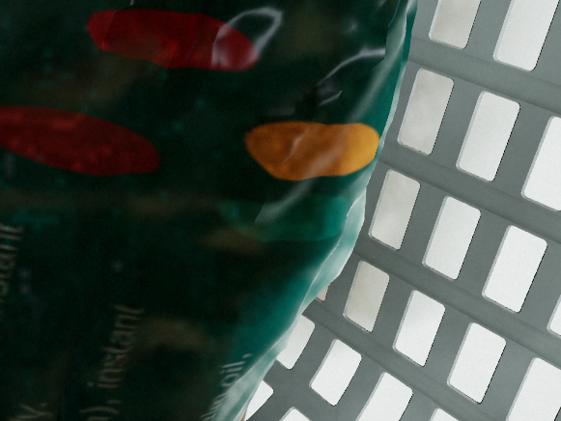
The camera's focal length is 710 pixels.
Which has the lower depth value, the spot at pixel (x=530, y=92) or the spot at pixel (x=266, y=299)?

spot at pixel (x=266, y=299)

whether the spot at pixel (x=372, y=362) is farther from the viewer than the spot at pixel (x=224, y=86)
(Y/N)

Y

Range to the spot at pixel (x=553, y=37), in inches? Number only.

8

